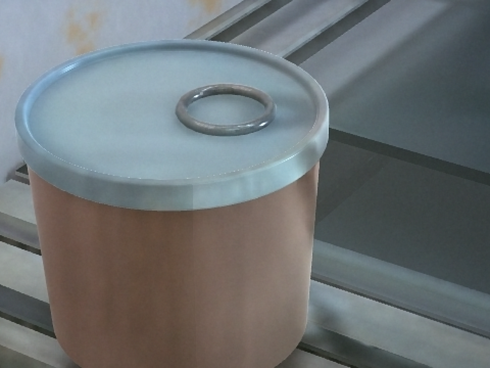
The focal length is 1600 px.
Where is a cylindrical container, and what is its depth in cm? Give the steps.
Location: (148, 161)
Endpoints: (32, 203), (316, 203)
Span in pixels = 316 - 32 = 284 px
True span: about 6.6 cm
Distance from the camera = focal length * true span / span in pixels = 1600 * 6.6 / 284 = 37.2 cm
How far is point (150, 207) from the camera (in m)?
0.349
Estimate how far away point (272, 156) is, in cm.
35.9
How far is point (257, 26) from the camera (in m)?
0.560
